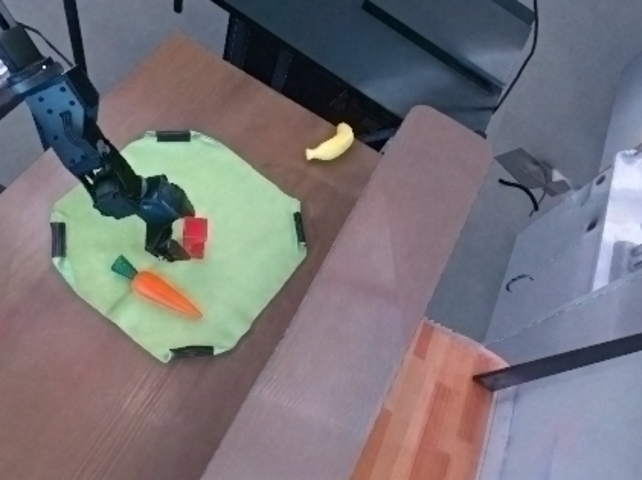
Which one's nearer, the orange carrot @ (148,281) or the dark grey slab @ (453,12)? the orange carrot
How far into the scene is the spot at pixel (23,233), counting from the camera? 59.0 centimetres
Would you say the spot at pixel (84,331) sits under 23 centimetres away from the camera? no
The spot at pixel (99,302) and the spot at pixel (267,201): which of them is farther from the lens? the spot at pixel (267,201)
